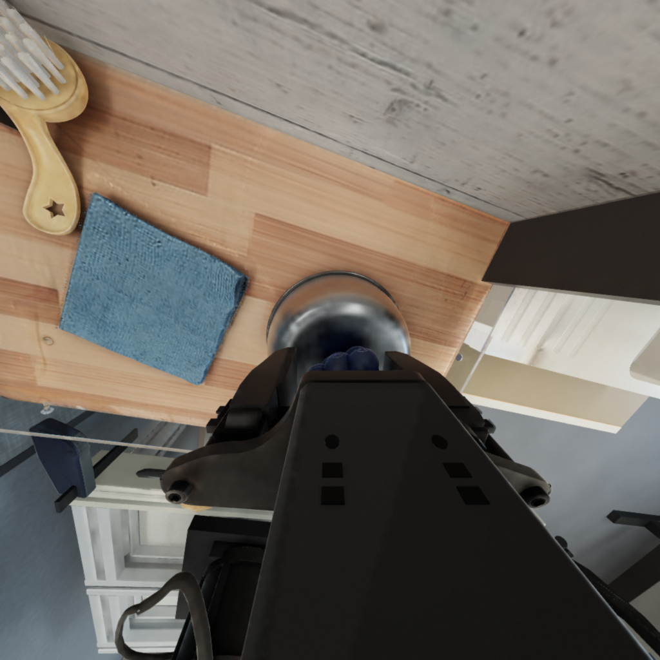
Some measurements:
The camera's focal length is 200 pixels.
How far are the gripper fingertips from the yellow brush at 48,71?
21.5 centimeters
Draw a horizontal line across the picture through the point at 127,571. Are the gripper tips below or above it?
above
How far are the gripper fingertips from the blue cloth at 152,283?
14.7 centimeters
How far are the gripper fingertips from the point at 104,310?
17.9 centimeters
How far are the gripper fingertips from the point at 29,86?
20.6 centimeters
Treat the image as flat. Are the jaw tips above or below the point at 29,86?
below
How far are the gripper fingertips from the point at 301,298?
5.0 centimeters
